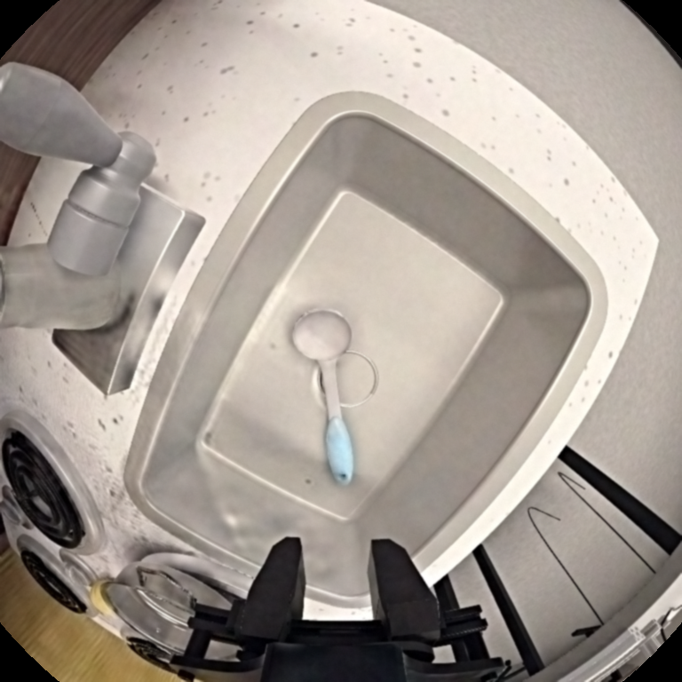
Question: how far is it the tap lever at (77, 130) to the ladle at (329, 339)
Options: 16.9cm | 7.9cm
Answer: 16.9cm

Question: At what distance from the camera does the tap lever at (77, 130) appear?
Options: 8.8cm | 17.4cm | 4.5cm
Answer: 4.5cm

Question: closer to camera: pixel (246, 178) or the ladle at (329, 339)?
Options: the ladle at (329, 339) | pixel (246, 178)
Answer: pixel (246, 178)

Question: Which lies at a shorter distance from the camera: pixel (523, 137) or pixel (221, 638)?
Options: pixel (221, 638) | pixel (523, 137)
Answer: pixel (221, 638)

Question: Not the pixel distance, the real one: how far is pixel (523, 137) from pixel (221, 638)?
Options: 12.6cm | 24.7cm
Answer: 24.7cm

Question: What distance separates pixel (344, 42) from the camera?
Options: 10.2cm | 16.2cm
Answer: 10.2cm

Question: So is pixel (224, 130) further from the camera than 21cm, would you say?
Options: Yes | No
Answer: No

